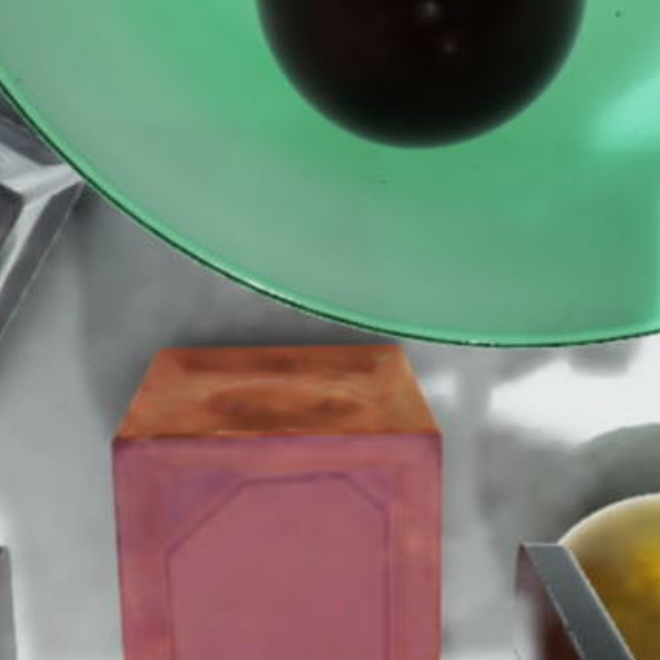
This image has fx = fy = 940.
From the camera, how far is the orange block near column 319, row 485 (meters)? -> 0.156 m
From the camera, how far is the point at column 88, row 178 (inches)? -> 4.2 in
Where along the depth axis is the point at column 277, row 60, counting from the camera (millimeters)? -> 155 mm
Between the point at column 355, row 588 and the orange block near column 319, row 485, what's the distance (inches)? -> 0.8 in
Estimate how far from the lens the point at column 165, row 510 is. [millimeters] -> 156 mm
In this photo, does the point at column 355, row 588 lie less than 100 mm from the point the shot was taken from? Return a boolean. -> false
